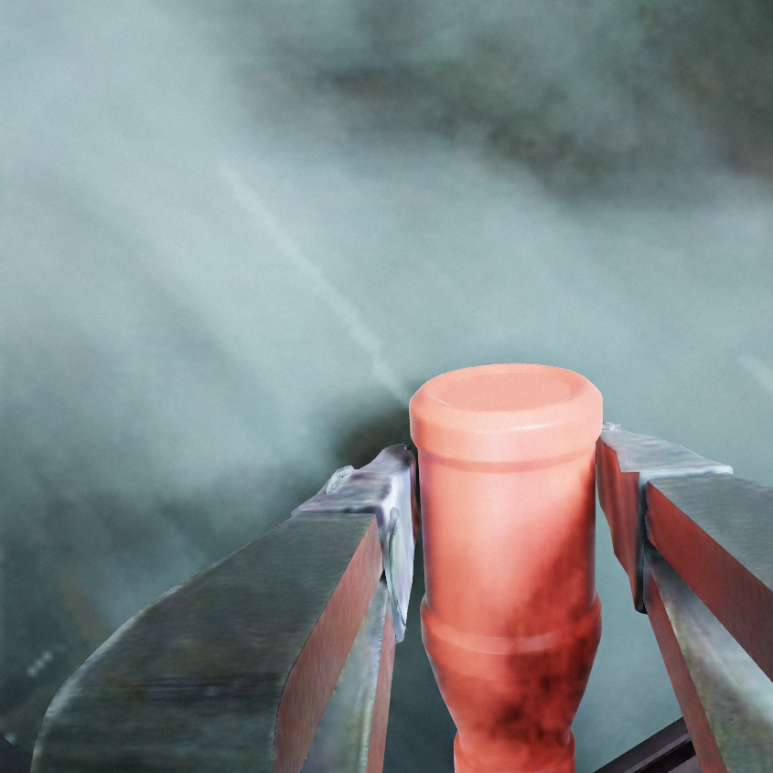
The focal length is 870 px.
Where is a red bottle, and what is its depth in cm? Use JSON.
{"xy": [525, 659], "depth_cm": 13.2}
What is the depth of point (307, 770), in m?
0.106
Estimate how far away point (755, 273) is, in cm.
17.5
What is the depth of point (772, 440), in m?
0.184
